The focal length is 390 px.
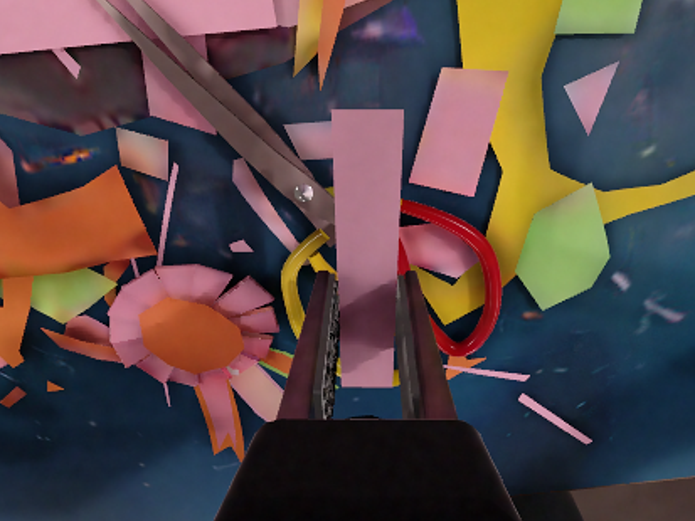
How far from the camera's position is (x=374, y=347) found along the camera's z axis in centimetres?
14.5

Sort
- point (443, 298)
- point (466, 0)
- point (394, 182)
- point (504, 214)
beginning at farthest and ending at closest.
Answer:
point (443, 298) → point (504, 214) → point (466, 0) → point (394, 182)

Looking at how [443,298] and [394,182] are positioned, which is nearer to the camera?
[394,182]

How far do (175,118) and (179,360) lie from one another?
0.123 meters

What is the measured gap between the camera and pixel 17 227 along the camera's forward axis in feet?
0.591

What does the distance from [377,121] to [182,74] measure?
8.4 cm

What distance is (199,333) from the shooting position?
0.205m

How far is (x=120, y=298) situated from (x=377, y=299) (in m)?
0.133

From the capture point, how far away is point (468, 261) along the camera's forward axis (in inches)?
7.31

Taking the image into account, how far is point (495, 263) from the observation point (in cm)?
17.7

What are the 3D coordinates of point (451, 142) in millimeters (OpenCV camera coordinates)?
(43, -49, 160)

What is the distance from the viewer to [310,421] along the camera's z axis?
4.1 centimetres

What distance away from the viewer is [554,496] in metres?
0.368

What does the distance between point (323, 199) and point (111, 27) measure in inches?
3.78

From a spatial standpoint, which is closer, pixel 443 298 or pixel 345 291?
pixel 345 291

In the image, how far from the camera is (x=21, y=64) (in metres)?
0.156

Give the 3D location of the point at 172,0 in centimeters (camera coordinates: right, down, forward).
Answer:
(-6.0, -9.0, 14.1)
